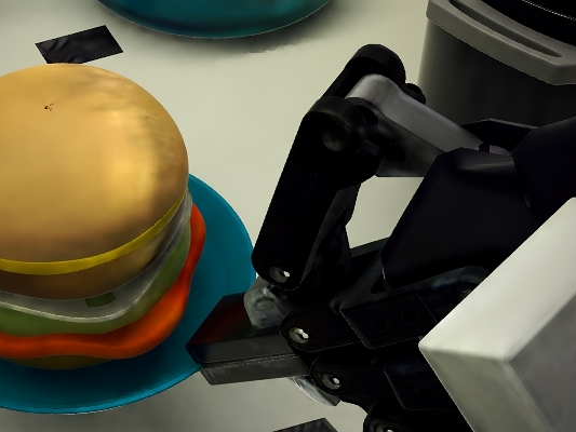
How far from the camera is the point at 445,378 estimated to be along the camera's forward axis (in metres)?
0.245

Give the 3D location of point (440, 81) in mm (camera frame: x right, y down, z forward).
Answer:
(49, -43, 525)

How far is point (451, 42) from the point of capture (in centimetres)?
51.3

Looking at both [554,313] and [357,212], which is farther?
[357,212]

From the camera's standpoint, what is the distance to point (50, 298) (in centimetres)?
40.9

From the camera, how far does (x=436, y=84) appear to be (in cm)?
52.8

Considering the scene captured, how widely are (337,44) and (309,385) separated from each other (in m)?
0.234

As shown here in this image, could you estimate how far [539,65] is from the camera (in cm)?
46.6

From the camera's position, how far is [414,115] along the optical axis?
0.349m

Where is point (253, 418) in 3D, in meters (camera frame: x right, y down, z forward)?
(-0.010, 0.060, 0.487)

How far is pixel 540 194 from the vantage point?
324 millimetres

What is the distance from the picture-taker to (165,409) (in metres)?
0.487

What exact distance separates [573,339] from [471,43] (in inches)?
9.96

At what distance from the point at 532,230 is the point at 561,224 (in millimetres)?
83

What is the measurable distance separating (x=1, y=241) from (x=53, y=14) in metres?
0.239

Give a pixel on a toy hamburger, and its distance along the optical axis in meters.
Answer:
(105,230), 0.398 meters

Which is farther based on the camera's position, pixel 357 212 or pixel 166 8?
pixel 166 8

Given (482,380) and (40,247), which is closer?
(482,380)
